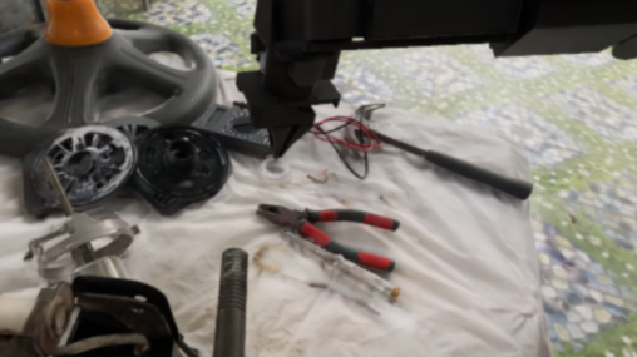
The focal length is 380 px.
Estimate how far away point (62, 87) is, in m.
0.53
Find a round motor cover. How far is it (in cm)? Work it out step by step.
Location: (88, 187)
Opposite edges: (22, 174), (138, 163)
Apparent size = √((138 - 22)² + (174 - 163)²) = 117 px
Real size ≈ 14.1 cm
Distance = focal length · real size / apparent size = 380 · 14.1 / 117 = 45.8 cm
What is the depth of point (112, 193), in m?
0.43
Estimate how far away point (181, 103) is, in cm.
55.4
